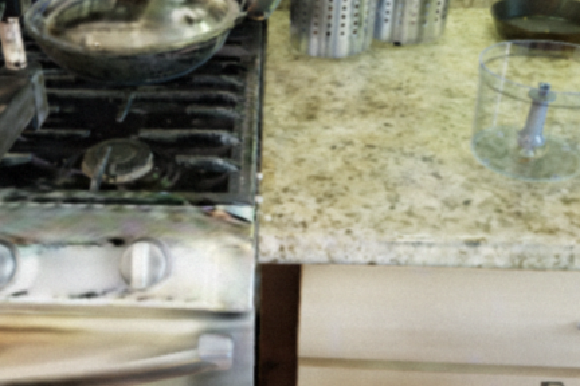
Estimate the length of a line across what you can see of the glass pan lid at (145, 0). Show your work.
Physical span ≈ 26.0 cm
Edges: (37, 0), (234, 0)
Span in the image = 234 - 37 = 197 px
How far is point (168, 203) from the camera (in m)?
0.69
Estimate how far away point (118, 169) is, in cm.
77.9
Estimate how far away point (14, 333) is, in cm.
68.6
